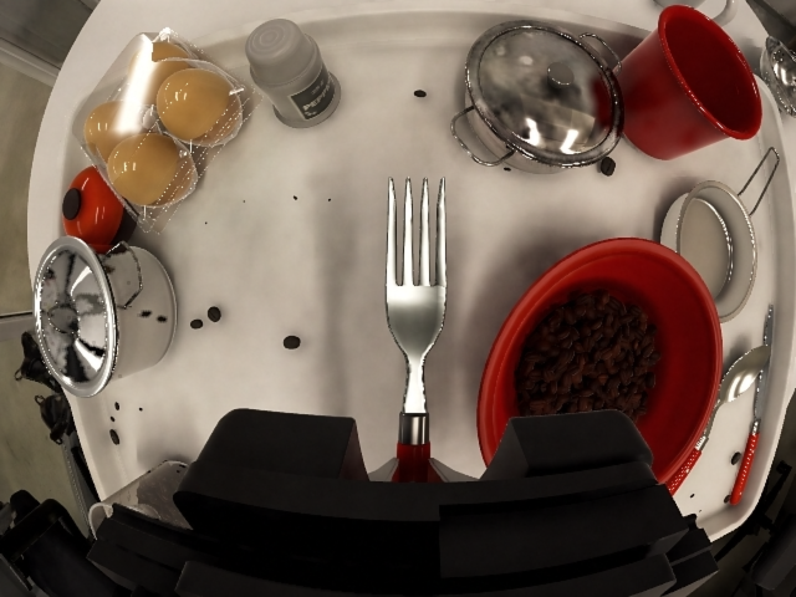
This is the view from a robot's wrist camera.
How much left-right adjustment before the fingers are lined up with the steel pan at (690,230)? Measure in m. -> Right by 0.208 m
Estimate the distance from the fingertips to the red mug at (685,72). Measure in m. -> 0.316 m
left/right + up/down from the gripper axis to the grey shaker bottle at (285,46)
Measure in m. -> Left by 0.061 m; up by 0.180 m
